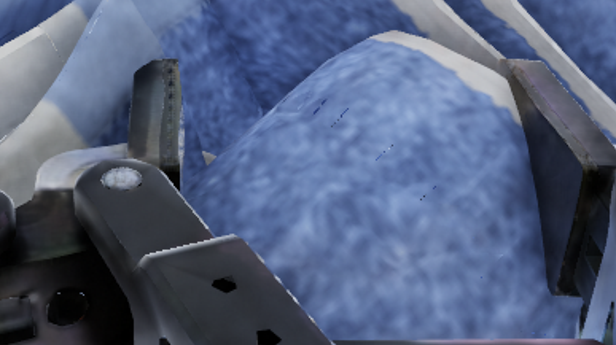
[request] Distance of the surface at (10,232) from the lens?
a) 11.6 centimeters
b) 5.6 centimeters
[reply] a
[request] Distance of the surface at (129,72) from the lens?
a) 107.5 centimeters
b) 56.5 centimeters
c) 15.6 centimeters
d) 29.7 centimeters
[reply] c
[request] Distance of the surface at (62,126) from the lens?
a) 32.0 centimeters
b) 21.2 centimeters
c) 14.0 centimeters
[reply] c
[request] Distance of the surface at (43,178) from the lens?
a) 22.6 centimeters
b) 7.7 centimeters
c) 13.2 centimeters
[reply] c
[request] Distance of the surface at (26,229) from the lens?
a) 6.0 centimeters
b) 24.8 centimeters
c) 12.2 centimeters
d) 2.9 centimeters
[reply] c
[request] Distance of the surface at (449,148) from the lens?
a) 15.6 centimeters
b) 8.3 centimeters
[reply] a
